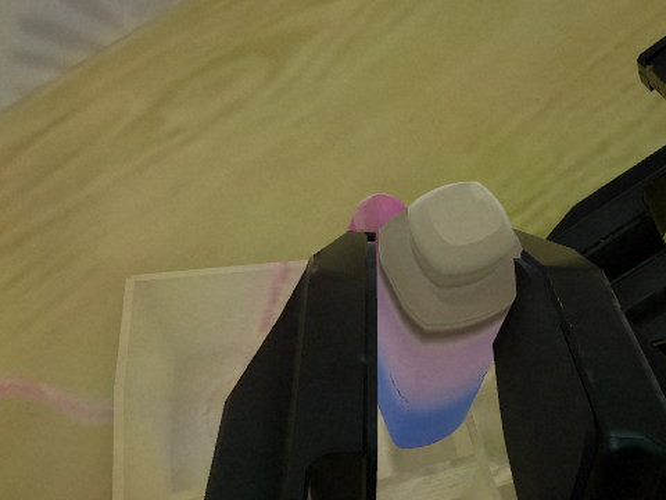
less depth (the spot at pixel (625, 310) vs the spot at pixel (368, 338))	the spot at pixel (368, 338)
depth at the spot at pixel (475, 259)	3.1 in
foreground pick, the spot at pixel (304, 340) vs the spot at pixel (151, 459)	the spot at pixel (304, 340)
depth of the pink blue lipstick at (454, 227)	3.1 in
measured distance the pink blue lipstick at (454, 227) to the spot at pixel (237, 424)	1.3 in
